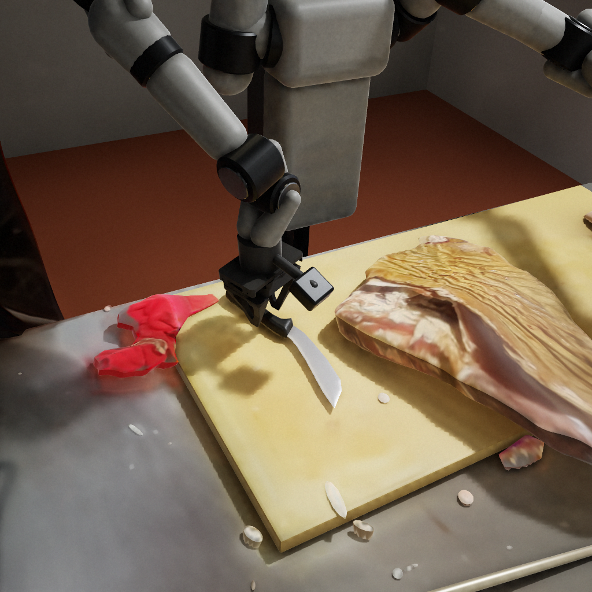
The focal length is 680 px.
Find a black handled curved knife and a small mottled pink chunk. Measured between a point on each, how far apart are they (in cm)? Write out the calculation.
Black handled curved knife: pixel (318, 366), depth: about 91.2 cm
Small mottled pink chunk: pixel (532, 452), depth: about 84.3 cm
Difference in the image plane: about 28.0 cm
Depth difference = 91.2 - 84.3 = 6.9 cm
Total distance = sqrt(difference in the image plane^2 + depth difference^2) = sqrt(28.0^2 + 6.9^2) = 28.8 cm
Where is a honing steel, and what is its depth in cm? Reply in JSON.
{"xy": [496, 577], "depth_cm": 69.9}
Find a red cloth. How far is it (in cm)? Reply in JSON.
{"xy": [150, 354], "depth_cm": 91.7}
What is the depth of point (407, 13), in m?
1.090
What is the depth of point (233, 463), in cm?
80.4
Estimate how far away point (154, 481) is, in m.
0.798
